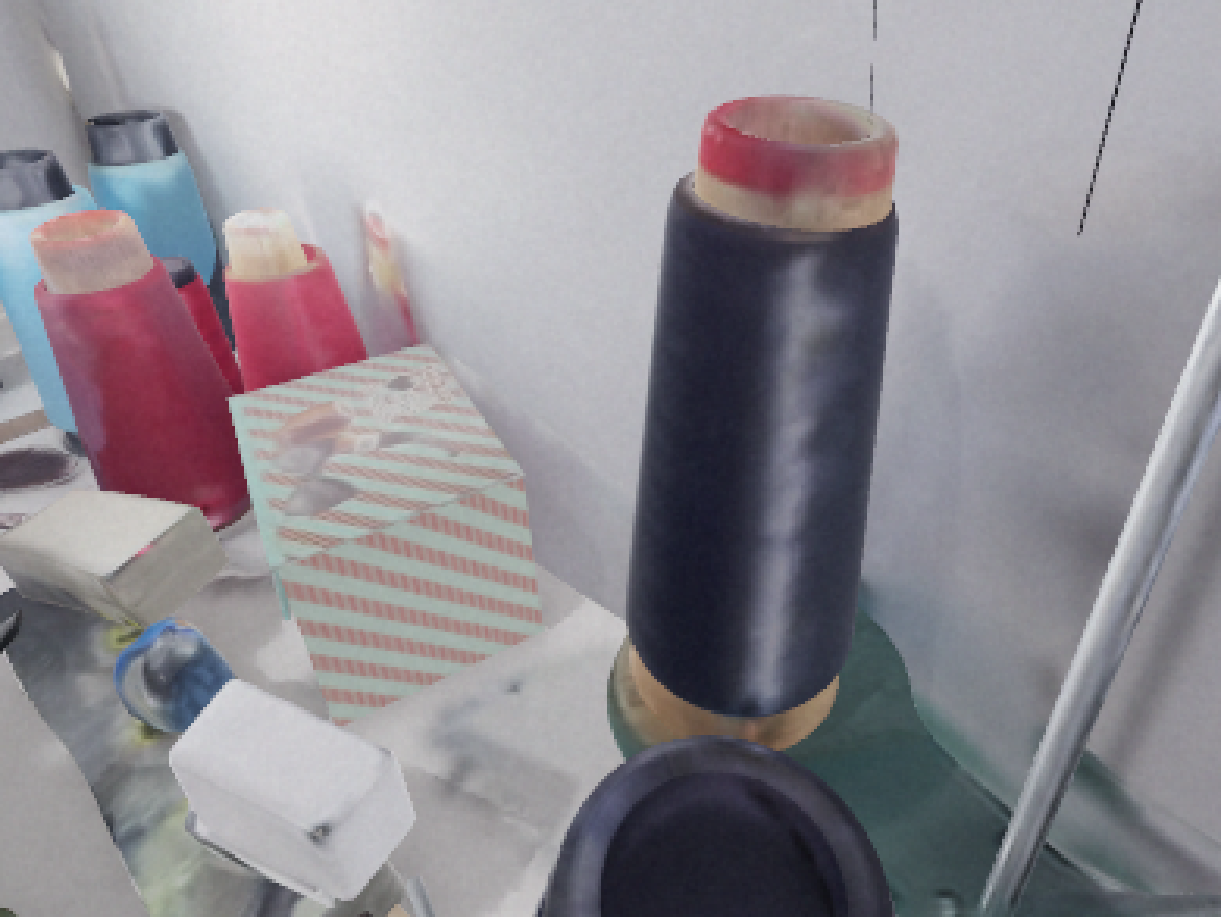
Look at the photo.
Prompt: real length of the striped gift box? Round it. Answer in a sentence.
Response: Judging from the image, the striped gift box is about 16 cm long.

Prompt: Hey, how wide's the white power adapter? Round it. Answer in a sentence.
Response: The real width of the white power adapter is roughly 7 cm.

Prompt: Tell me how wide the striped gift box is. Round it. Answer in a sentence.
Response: The true width of the striped gift box is 10 cm.

